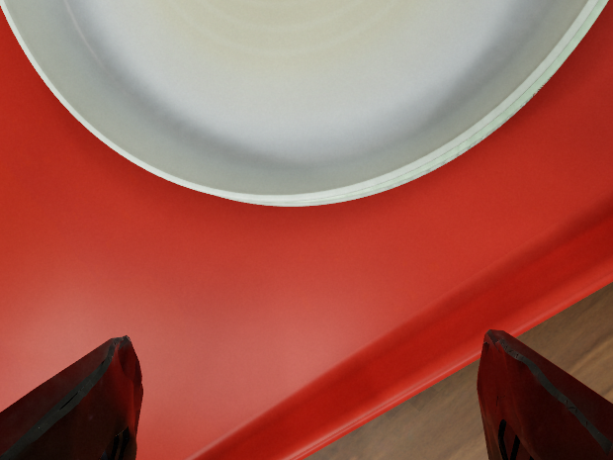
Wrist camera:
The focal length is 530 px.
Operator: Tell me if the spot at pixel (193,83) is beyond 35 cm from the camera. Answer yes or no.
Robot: no
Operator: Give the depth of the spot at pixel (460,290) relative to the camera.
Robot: 16.9 cm
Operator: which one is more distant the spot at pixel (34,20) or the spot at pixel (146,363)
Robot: the spot at pixel (146,363)
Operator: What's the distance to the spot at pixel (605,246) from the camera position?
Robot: 14.5 cm
